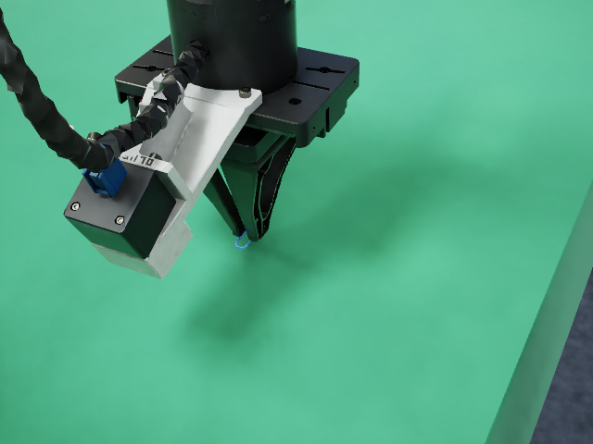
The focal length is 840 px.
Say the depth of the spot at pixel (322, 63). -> Around 39.6cm.
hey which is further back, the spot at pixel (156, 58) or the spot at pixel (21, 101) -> The spot at pixel (156, 58).
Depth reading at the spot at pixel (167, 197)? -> Around 33.8cm.
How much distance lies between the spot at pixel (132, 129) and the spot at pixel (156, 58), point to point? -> Around 10.0cm.
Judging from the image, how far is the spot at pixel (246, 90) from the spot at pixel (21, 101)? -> Around 12.3cm.
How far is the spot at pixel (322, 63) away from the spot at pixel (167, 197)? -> Around 10.9cm.
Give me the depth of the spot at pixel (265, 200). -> Around 44.5cm.
